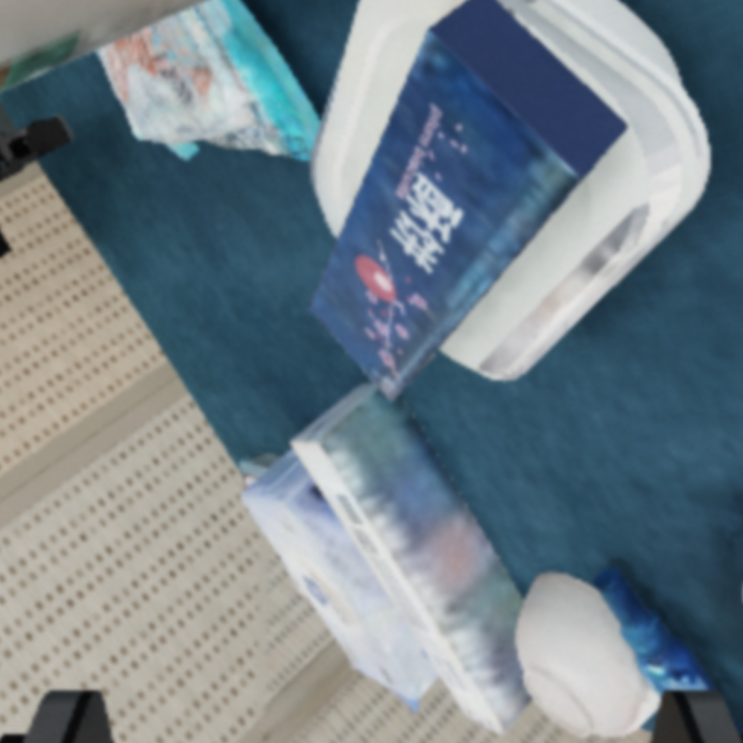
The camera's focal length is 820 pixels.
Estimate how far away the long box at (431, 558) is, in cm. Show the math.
Real size ≈ 8.5 cm
Opposite edges: (383, 590), (479, 528)
Size in pixels = √((479 - 383)² + (590 - 528)²) = 114 px
Depth = focal length · real size / size in pixels = 820 · 8.5 / 114 = 61.1 cm
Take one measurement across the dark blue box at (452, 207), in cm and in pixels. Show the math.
Real size ≈ 6.0 cm
Opposite edges: (377, 143), (514, 260)
Size in pixels = √((514 - 377)² + (260 - 143)²) = 180 px
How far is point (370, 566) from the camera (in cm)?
62.0
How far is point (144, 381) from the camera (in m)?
1.28
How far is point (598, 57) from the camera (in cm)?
23.7
